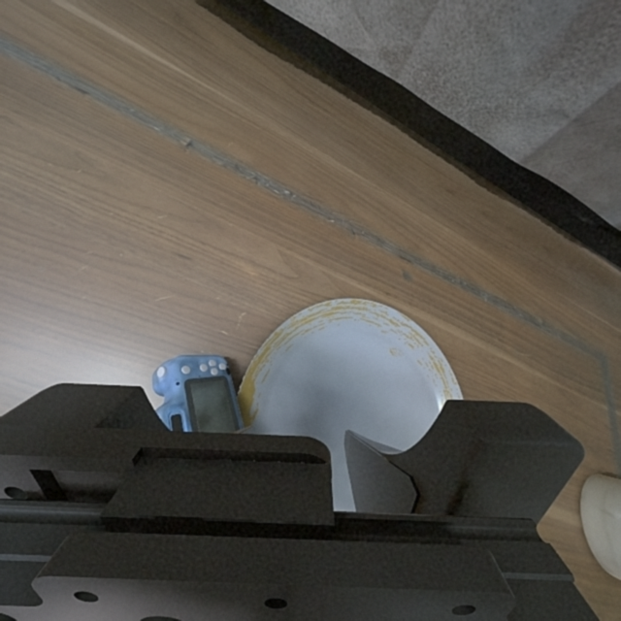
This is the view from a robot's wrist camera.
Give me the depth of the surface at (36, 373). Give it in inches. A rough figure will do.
In this image, the depth of the surface at (36, 373) is roughly 7 inches.
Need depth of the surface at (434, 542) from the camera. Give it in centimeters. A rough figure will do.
Seen from the camera, the surface at (434, 542) lies at a depth of 3 centimeters.
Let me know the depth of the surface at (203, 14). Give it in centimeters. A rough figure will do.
Relative to the camera, the surface at (203, 14) sits at a depth of 34 centimeters.
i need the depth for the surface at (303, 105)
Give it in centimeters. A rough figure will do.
Seen from the camera, the surface at (303, 105) lies at a depth of 35 centimeters.
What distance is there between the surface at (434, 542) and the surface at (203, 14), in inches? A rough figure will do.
The surface at (434, 542) and the surface at (203, 14) are 23 inches apart.
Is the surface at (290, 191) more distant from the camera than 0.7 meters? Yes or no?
No.
